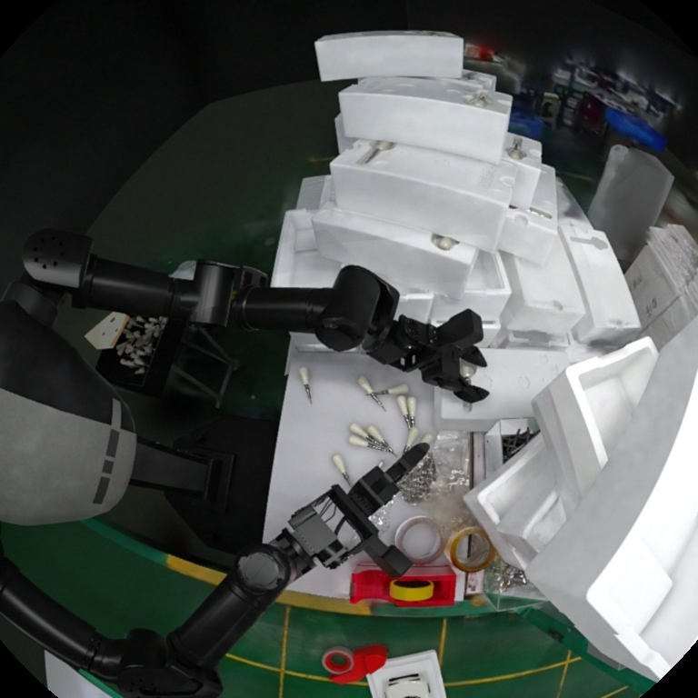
<question>Estimate the camera's range to the surface at (638, 257). [m]</question>
<answer>1.028 metres</answer>
<question>Estimate the camera's range to the white foam box near (372, 54). [m]</question>
<answer>0.471 metres</answer>
<question>Estimate the camera's range to the surface at (428, 601). [m]</question>
<answer>0.440 metres</answer>
<question>Estimate the camera's range to the surface at (40, 374). [m]</question>
<answer>0.262 metres</answer>
<question>Estimate the camera's range to the surface at (673, 324). [m]</question>
<answer>0.872 metres</answer>
<question>Estimate the camera's range to the surface at (196, 625). [m]</question>
<answer>0.261 metres</answer>
<question>Which is further off, the surface at (430, 175) or the surface at (235, 466)?</question>
<answer>the surface at (235, 466)</answer>
